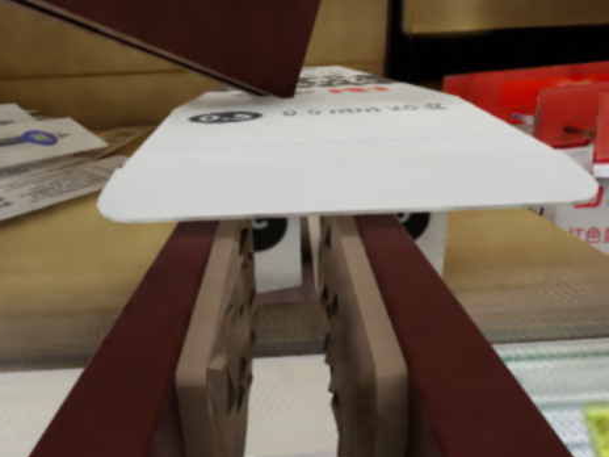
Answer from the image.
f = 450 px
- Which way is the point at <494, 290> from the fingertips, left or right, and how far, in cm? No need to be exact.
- right: 5 centimeters
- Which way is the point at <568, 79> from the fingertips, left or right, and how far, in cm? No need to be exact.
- right: 17 centimeters
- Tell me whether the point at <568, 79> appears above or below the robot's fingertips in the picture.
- above
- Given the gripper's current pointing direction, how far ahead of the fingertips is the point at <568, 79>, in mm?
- 227 millimeters
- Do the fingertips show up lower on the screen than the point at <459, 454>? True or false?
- false
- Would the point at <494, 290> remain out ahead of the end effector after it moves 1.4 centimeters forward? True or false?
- true
